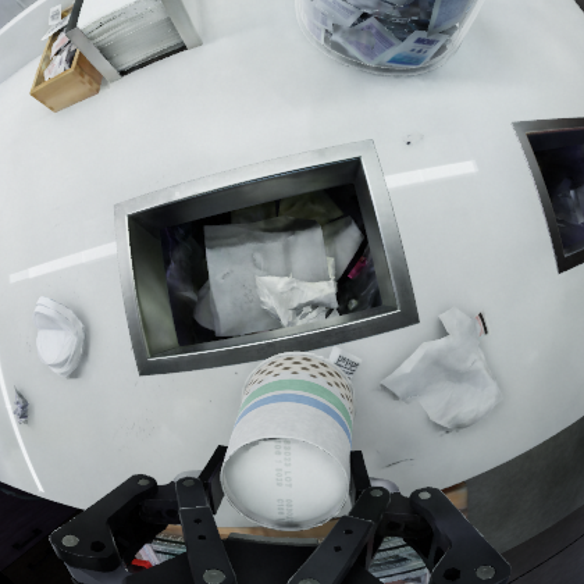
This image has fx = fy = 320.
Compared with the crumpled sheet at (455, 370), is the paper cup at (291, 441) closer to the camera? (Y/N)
Y

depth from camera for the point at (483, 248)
~0.275 meters

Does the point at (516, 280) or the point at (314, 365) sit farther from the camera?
The point at (516, 280)

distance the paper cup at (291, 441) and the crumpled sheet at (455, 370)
~0.206 meters

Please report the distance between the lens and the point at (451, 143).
~0.275 meters

